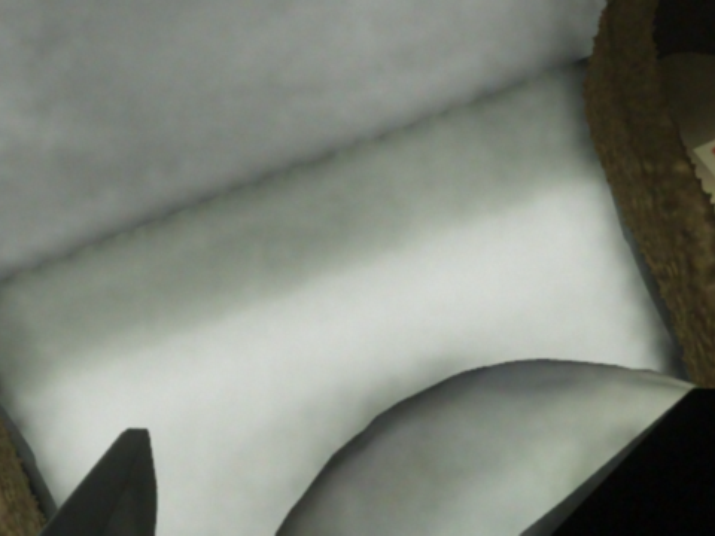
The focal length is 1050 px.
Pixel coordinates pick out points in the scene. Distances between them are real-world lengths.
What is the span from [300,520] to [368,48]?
0.693ft

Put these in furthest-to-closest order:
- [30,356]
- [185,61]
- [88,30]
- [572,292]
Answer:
[30,356] > [572,292] > [185,61] > [88,30]

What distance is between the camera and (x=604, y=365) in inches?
7.01

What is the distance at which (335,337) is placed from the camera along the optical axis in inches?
14.11

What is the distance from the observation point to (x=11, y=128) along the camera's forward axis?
32.5 cm

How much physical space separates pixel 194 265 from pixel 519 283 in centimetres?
11.6

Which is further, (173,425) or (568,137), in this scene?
(568,137)

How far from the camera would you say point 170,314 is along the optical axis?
0.373 metres

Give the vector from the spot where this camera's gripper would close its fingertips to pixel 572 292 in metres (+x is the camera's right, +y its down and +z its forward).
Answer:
(0.066, -0.018, 0.210)

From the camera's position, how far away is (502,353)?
346 mm

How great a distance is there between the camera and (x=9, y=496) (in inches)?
11.53

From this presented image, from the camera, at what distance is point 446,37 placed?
35.6 centimetres

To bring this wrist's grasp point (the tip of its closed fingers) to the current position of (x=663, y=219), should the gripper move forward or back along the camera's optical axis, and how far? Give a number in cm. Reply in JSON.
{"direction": "forward", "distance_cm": 14.9}

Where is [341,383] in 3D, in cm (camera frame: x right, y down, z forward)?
(-0.5, 3.9, 35.1)

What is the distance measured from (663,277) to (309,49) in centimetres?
13.1

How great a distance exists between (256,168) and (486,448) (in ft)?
0.798

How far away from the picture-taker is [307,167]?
1.281ft

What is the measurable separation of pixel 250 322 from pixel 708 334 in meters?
0.157

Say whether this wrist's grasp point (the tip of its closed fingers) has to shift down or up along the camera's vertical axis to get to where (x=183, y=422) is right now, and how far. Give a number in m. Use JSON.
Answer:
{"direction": "down", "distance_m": 0.026}

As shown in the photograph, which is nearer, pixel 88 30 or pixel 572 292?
pixel 88 30

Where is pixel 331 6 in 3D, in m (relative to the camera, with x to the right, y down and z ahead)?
(-0.008, -0.081, 0.325)

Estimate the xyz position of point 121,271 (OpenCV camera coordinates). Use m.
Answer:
(-0.087, 0.001, 0.384)

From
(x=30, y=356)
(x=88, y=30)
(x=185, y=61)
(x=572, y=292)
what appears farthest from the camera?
(x=30, y=356)

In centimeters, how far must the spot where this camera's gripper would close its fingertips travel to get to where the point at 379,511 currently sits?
1.7

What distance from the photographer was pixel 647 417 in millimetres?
158

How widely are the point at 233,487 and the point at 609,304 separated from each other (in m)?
0.137

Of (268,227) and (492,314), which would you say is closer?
(492,314)
